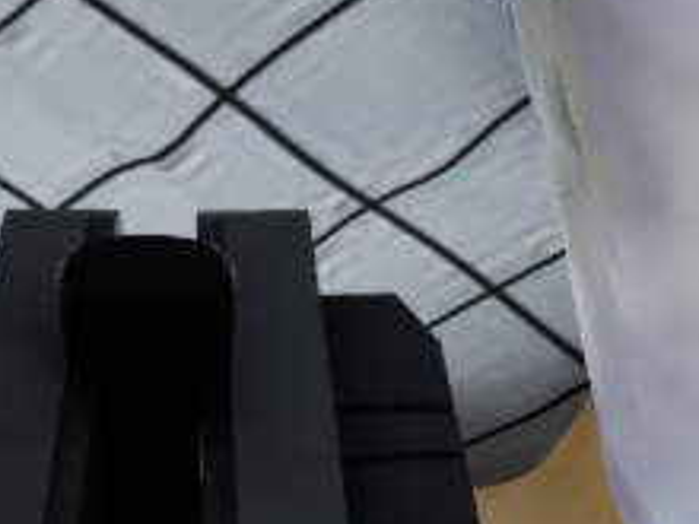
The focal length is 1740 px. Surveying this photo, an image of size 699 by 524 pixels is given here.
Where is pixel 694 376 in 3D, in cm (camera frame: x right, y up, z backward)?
(3.8, -1.3, -19.5)

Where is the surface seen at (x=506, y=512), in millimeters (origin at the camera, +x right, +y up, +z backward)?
(31, -49, -346)

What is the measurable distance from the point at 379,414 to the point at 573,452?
26.2 centimetres

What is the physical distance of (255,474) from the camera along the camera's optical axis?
82mm

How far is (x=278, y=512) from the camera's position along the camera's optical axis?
0.08m

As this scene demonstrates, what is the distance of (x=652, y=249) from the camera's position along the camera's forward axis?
178 millimetres

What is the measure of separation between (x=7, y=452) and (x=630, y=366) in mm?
128

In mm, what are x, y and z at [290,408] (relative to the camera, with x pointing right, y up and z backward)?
(-3, -7, -86)

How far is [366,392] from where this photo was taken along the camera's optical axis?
94 millimetres

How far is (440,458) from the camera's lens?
0.296 ft

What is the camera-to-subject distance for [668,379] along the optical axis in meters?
0.20

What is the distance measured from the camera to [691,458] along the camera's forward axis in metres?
0.21

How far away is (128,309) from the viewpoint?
0.271ft

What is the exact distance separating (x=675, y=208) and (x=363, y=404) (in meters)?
0.09

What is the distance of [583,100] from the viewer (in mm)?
165
